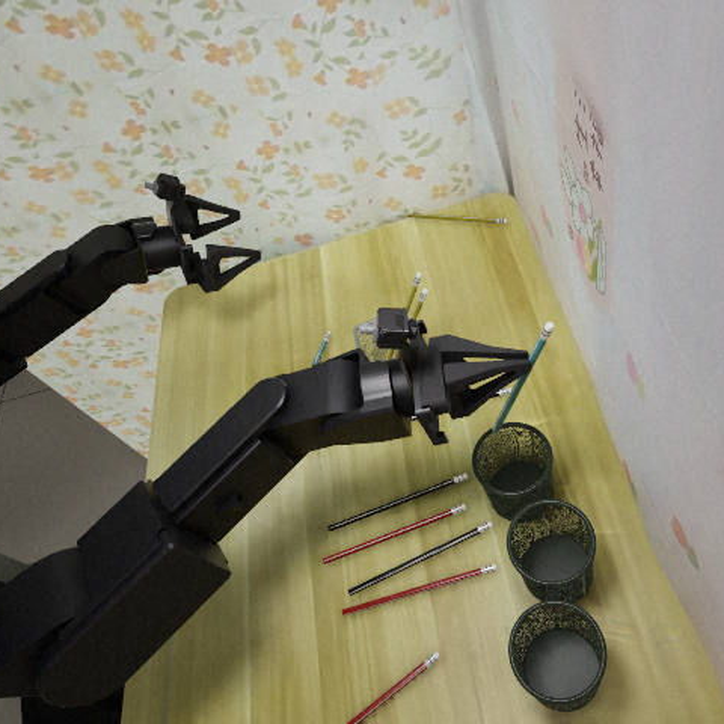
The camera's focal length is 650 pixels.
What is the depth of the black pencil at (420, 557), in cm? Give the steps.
Physical size ~ 18.3 cm
Edge pixels: (348, 593), (491, 523)
Size in pixels = sqrt((491 - 348)**2 + (593 - 523)**2) = 159 px
Depth = focal length * physical size / size in pixels = 650 * 18.3 / 159 = 74.8 cm
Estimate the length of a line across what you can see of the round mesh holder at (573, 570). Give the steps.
Physical size ~ 8.6 cm
Edge pixels: (507, 551), (595, 551)
Size in pixels = 595 - 507 = 88 px
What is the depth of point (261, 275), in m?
1.088
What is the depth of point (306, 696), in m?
0.701
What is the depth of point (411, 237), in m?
1.061
